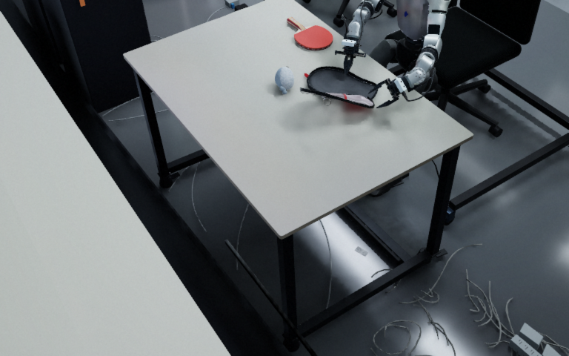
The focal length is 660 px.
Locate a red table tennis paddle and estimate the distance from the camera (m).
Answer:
[321, 35], 2.744 m

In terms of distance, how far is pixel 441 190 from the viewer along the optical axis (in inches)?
100.01

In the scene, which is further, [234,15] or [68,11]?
[68,11]

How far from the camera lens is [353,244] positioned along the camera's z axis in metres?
2.96

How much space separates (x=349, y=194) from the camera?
2127 mm

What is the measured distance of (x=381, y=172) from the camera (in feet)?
7.19

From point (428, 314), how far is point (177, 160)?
142.5 cm

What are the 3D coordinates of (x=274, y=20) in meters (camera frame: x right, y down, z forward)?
(-0.044, -0.686, 2.870)

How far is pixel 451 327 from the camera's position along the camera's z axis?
2646mm

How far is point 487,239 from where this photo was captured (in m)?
2.95

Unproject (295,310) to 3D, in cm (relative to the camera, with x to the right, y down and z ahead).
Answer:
(4.0, 48.7, 242.5)

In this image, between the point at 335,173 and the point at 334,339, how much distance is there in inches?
31.00

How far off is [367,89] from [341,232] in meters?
0.78

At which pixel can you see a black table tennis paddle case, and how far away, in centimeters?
(337, 84), 253.2 centimeters

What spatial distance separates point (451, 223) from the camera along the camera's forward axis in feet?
9.92

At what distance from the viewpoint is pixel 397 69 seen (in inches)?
143.62

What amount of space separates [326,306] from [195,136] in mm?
926

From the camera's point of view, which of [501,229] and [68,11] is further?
[68,11]

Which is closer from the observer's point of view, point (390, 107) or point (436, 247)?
point (390, 107)
